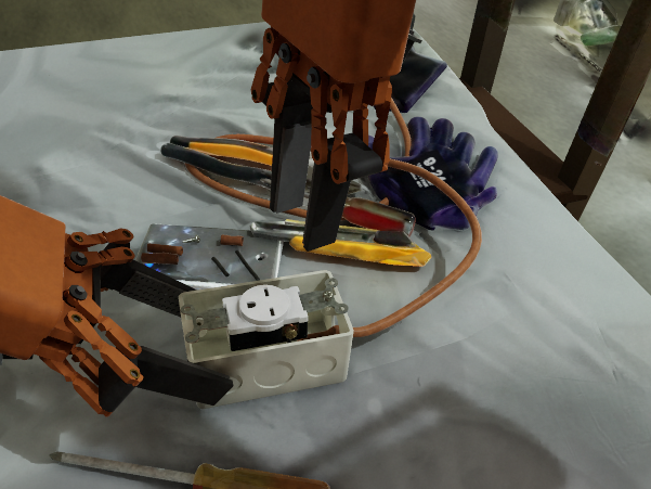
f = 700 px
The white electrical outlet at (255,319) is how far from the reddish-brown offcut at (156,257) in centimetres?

14 cm

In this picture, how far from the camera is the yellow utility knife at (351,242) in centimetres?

55 cm

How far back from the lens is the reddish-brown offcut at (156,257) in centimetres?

53 cm

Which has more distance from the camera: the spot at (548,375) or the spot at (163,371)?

the spot at (548,375)

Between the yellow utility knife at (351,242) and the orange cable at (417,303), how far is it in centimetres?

9 cm

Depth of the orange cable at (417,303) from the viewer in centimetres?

49 cm

